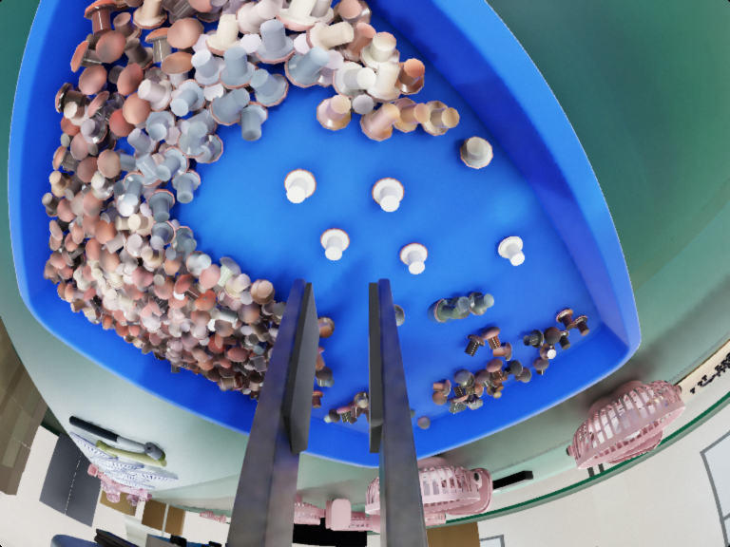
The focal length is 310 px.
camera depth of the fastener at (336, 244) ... 12.4 centimetres
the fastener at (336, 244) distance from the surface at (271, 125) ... 5.3 centimetres
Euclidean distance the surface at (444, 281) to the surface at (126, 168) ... 15.3 centimetres
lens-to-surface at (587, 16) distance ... 6.9 centimetres
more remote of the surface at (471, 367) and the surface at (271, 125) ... the surface at (471, 367)
